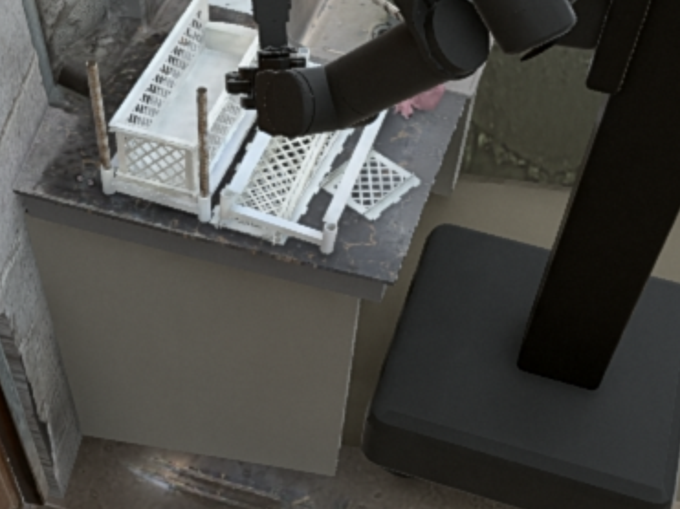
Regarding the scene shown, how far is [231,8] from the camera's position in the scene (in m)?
2.126

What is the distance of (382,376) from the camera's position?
2.171 m

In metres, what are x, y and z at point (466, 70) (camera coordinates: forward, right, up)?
(1.107, 0.123, 0.180)

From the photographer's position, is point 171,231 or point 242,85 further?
point 171,231

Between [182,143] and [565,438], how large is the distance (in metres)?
0.952

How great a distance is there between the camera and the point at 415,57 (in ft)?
3.661

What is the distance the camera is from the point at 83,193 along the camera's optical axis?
1.776 meters

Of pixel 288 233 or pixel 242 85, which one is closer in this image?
pixel 242 85

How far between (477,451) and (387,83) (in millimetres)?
1088

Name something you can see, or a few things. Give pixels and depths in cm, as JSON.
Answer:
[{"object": "white lattice panel", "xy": [312, 154], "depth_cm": 185.6}]

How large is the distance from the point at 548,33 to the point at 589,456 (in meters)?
1.187

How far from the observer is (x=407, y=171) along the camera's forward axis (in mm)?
1860

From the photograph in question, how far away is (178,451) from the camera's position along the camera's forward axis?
2.330m

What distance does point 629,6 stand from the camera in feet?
5.067

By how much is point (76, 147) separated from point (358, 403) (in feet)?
3.066

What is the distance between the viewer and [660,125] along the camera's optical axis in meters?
1.690

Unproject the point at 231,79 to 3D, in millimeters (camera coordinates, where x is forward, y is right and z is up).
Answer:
(1485, -147, 234)
